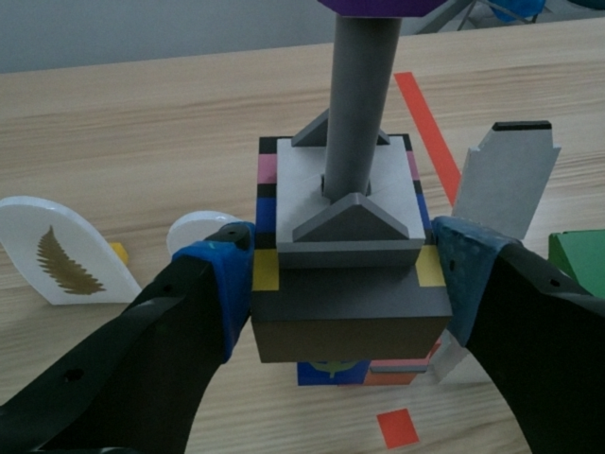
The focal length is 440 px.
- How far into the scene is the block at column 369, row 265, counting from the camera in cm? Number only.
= 10.2
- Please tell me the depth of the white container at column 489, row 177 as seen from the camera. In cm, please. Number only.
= 22.7
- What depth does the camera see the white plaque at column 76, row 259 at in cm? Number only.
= 26.3
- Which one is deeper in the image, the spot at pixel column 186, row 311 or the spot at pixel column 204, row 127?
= spot at pixel column 204, row 127
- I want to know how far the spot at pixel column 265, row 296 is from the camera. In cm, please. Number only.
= 9.8
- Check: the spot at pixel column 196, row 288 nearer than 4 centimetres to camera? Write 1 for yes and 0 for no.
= 0
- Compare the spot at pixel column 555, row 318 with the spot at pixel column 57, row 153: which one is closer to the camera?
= spot at pixel column 555, row 318
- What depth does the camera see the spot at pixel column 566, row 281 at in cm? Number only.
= 8.3
